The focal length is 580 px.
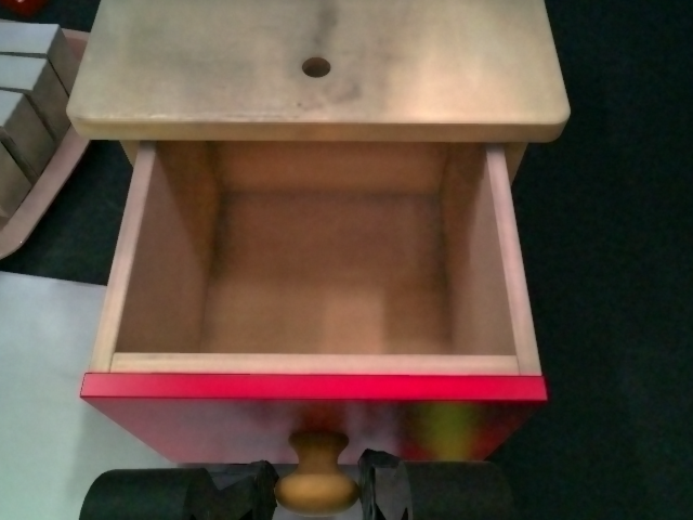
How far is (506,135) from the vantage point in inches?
6.91

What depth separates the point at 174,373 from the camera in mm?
146

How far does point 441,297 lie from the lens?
9.77 inches

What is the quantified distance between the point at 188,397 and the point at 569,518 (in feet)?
0.516

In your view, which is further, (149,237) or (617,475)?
(617,475)

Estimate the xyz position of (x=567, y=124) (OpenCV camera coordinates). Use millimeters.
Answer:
(120, -73, 315)

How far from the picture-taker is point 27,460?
22.3 centimetres

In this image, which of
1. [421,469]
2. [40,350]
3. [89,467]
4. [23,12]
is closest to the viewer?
[421,469]

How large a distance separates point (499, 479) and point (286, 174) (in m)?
0.182

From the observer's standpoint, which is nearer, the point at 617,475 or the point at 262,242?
the point at 617,475

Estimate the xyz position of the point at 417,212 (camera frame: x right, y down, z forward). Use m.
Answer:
(0.033, -0.022, 0.270)

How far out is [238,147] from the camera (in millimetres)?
247

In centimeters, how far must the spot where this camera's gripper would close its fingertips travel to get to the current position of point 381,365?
6.0

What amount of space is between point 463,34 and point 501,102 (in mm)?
31

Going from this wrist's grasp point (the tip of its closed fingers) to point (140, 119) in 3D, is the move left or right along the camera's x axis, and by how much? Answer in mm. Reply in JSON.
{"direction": "left", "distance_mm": 52}

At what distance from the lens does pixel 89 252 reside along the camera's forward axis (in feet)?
0.900

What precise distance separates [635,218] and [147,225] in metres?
0.229

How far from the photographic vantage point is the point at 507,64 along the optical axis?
0.182 m

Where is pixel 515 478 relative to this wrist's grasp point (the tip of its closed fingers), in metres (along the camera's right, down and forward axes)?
(0.074, 0.015, 0.041)

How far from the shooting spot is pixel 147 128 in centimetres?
17.3

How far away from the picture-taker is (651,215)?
286mm

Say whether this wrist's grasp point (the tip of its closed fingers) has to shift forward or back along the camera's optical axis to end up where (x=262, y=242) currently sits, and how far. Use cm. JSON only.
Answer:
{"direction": "forward", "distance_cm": 7.7}

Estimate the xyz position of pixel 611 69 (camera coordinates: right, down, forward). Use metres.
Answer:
(0.152, -0.109, 0.335)

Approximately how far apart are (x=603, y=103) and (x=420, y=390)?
24.8cm

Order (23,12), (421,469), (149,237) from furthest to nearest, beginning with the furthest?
(23,12) > (149,237) > (421,469)

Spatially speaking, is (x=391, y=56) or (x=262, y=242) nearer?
(x=391, y=56)

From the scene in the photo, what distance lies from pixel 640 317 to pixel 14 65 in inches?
12.31
